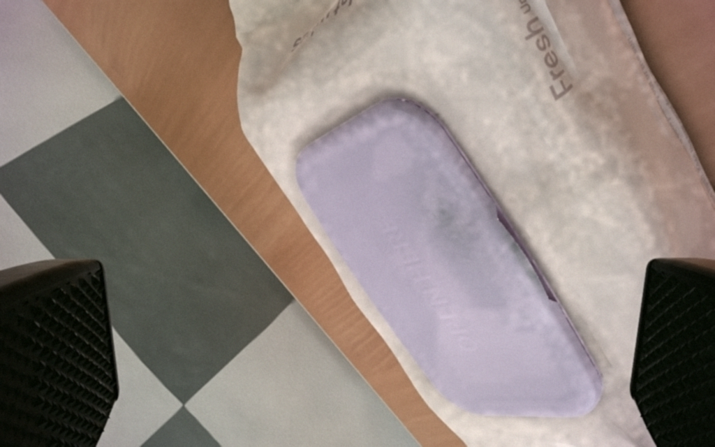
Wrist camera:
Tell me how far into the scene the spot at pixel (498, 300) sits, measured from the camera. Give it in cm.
18.4
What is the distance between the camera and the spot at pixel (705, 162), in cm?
20.5
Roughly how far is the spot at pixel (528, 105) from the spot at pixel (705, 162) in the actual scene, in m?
0.083
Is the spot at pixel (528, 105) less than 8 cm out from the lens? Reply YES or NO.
NO.
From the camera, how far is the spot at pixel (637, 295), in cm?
17.1
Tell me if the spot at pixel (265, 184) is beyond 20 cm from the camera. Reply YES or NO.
YES.
